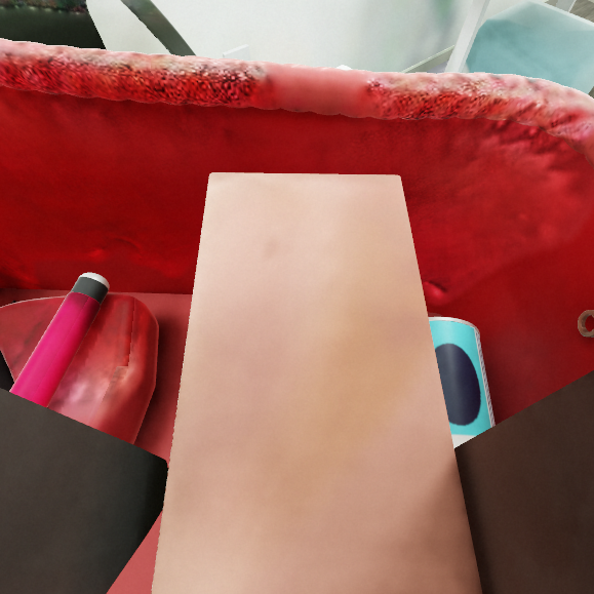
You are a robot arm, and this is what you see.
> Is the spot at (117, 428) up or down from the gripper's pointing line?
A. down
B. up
A.
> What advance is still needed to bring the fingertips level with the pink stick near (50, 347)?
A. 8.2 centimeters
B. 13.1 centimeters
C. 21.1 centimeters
A.
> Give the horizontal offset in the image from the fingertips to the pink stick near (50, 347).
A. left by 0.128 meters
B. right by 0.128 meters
A.
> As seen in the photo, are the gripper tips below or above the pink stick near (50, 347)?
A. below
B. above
A.
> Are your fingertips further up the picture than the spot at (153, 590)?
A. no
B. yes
B.
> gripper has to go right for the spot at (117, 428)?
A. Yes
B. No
B.
